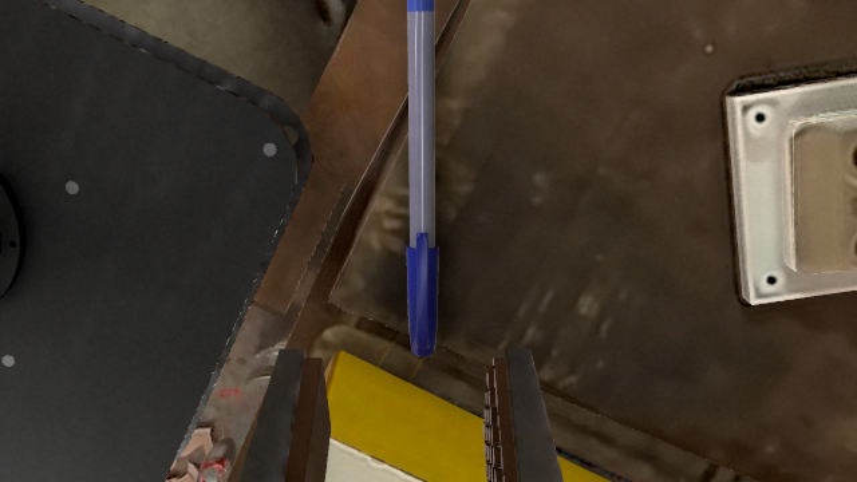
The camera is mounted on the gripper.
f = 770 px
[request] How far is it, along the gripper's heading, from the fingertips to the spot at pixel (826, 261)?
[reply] 3.1 inches
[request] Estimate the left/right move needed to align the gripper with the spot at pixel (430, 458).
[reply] right 0.2 inches
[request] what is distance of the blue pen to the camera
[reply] 8.8 inches
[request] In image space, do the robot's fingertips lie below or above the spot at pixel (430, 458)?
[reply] above
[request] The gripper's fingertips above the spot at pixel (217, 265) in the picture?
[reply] no
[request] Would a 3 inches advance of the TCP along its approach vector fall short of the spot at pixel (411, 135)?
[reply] yes
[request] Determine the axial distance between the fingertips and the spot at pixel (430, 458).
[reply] 1.8 inches
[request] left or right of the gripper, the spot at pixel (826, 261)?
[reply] right
